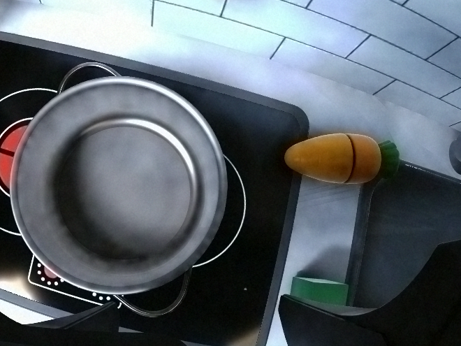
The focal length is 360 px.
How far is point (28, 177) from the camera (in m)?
0.20
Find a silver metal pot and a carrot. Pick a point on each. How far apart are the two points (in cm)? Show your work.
Silver metal pot: at (100, 214), depth ≈ 23.3 cm
Carrot: at (335, 147), depth ≈ 23.4 cm
Difference in the image plane ≈ 16.6 cm
Depth difference = 23.4 − 23.3 = 0.1 cm
Straight-line distance = √(difference in the image plane² + depth difference²) = √(16.6² + 0.1²) = 16.6 cm
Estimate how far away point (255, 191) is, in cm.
25.2
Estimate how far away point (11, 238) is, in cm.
22.0
